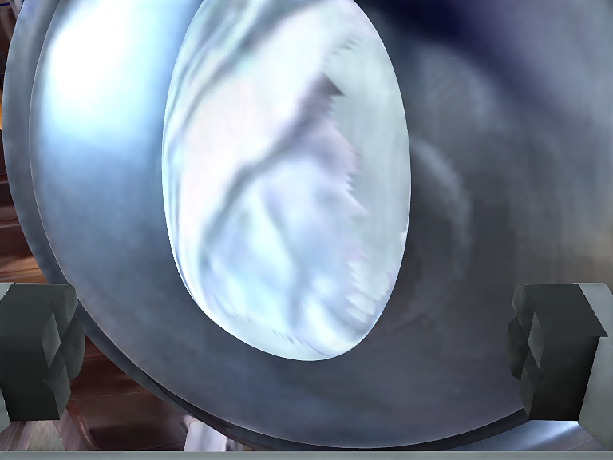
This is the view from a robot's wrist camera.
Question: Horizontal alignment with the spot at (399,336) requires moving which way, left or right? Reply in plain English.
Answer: Right, no doubt.

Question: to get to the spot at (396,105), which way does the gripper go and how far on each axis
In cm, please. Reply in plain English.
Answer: Head 2.7cm to the right, 0.8cm up and 8.4cm forward.

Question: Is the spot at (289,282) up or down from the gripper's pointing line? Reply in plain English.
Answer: In the gripper's own frame, the vertical direction toward the spot at (289,282) is down.

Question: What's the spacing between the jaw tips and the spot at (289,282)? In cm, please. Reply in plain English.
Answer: roughly 7.1cm

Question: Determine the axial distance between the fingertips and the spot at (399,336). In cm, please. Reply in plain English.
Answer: That'd be 10.0cm.

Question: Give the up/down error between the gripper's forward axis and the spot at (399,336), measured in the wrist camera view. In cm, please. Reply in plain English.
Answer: Target offset 8.6cm down.

